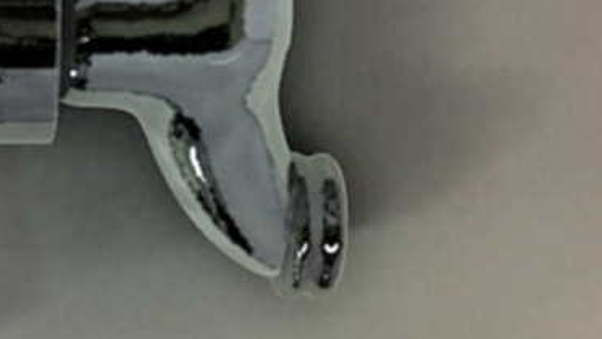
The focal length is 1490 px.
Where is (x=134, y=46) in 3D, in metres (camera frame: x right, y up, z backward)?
(-0.018, 0.013, -0.161)

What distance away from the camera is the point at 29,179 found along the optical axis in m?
0.19

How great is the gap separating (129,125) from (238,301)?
0.03 meters

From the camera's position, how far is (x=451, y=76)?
198 mm

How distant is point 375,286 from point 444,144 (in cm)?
2.2

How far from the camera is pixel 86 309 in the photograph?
199 mm

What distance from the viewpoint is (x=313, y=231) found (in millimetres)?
181

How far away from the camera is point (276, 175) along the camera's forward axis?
0.588 feet

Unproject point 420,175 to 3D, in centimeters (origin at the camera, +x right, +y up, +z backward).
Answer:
(1.6, -0.1, -20.2)

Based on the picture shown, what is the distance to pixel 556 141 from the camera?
205 millimetres

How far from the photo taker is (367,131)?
0.649 ft

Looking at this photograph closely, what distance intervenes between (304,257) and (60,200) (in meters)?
0.03

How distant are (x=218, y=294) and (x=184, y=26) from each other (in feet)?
0.17

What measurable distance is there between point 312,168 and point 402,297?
3.2cm

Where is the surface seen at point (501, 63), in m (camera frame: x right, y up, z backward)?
(0.026, 0.014, -0.198)

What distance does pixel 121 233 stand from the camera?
0.642 feet

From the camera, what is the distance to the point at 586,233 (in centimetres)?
21.1
